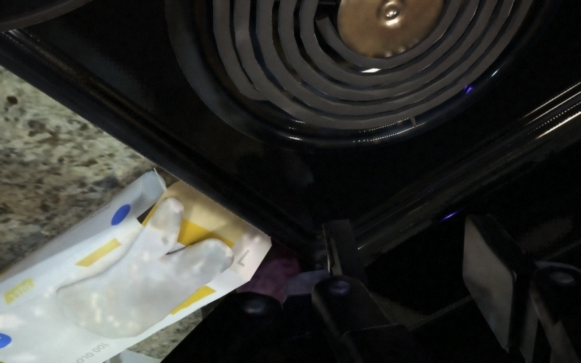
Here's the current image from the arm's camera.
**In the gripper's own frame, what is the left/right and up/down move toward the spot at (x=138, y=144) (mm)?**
left: 124, then down: 15

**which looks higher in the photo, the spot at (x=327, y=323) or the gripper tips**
the gripper tips

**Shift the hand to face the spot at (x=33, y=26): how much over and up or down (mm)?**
left: 160, then up: 56

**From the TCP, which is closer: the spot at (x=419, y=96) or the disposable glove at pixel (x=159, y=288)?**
spot at (x=419, y=96)

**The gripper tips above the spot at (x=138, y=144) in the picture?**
no

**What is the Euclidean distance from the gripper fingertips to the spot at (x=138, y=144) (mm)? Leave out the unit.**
221

